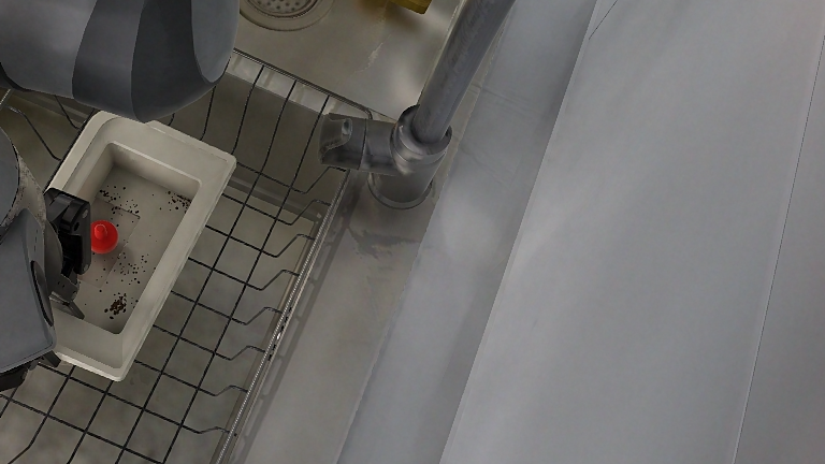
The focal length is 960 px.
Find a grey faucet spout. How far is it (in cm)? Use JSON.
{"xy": [472, 17], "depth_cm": 51.8}
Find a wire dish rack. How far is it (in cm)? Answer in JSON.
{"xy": [227, 443], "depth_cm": 64.1}
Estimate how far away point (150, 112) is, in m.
0.429
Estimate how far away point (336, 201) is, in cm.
72.0
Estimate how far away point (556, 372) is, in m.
0.494
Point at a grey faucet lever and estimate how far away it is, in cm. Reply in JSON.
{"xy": [336, 129], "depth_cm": 62.6}
